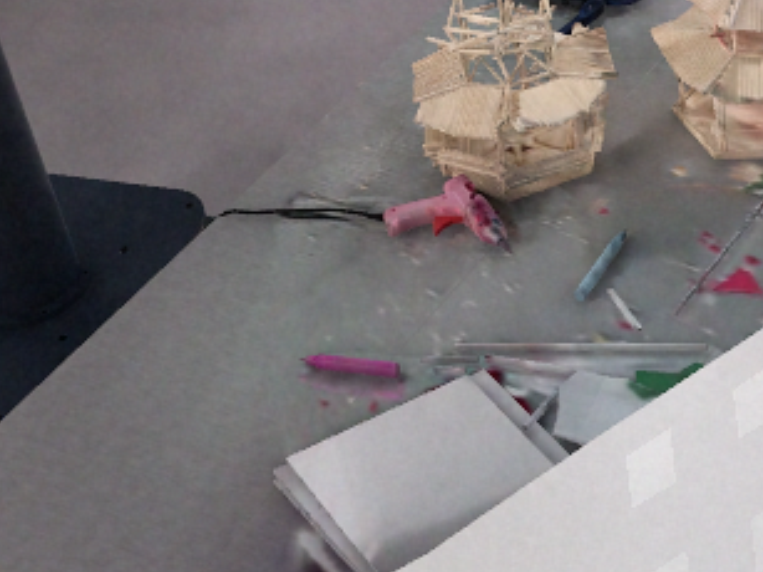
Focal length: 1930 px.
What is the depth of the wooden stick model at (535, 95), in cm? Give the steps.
True size ≈ 21.2 cm
Opposite edges: (442, 40), (603, 136)
Size in pixels = √((603 − 442)² + (136 − 40)²) = 187 px
Depth = focal length × true size / size in pixels = 1930 × 21.2 / 187 = 218.8 cm
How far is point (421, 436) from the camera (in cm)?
184.2
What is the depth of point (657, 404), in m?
1.431
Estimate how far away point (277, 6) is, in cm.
381.6
